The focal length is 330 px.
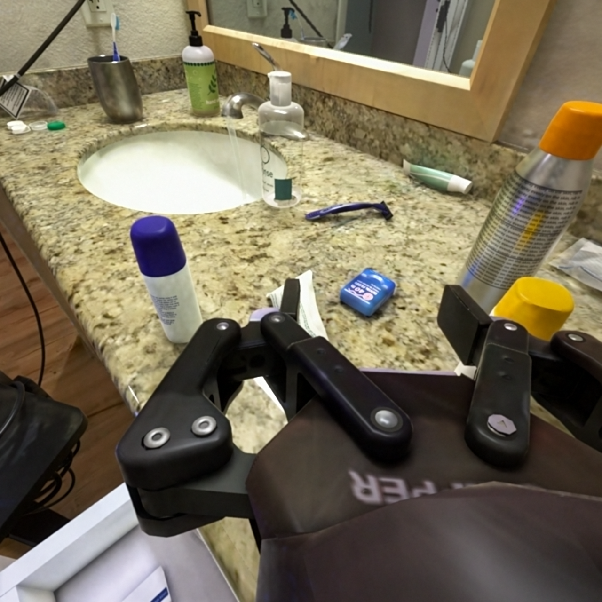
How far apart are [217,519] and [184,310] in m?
0.22

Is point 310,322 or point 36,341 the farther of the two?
point 36,341

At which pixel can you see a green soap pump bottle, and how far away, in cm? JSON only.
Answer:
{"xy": [199, 68], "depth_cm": 70.4}

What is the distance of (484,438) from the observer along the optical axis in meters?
0.07

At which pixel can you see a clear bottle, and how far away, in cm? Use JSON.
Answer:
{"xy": [278, 181], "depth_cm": 45.3}

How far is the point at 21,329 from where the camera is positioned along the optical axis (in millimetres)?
1366

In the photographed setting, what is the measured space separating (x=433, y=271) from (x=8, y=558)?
488 millimetres

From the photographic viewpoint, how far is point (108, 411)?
1125mm

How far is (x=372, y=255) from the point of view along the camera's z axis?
41.1cm

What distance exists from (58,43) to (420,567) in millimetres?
1082

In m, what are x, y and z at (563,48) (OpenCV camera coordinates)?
(0.310, -0.298, 0.391)

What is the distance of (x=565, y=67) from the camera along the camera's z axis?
397 millimetres

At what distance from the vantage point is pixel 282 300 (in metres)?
0.14

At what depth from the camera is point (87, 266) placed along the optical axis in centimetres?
38.1

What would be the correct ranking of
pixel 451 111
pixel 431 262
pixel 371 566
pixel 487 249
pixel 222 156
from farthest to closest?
1. pixel 222 156
2. pixel 451 111
3. pixel 431 262
4. pixel 487 249
5. pixel 371 566

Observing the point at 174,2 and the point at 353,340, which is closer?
the point at 353,340

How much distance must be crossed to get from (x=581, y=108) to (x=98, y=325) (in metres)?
0.40

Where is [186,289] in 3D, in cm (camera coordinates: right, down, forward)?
(-9.3, -0.9, 27.0)

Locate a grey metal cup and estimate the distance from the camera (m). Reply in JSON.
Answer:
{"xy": [114, 79], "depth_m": 0.666}

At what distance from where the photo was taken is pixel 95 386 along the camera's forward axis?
46.84 inches

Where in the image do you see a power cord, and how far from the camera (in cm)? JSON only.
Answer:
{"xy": [41, 336], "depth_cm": 97.0}
